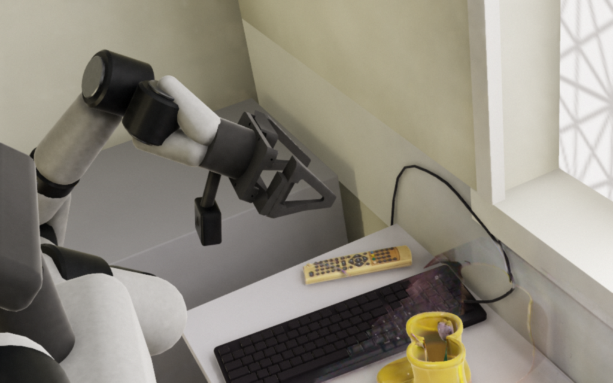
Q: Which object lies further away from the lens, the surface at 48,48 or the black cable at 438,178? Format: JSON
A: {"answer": "surface at 48,48"}
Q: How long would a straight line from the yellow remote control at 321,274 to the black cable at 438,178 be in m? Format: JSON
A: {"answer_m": 0.28}
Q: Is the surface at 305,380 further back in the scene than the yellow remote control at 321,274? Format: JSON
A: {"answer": false}
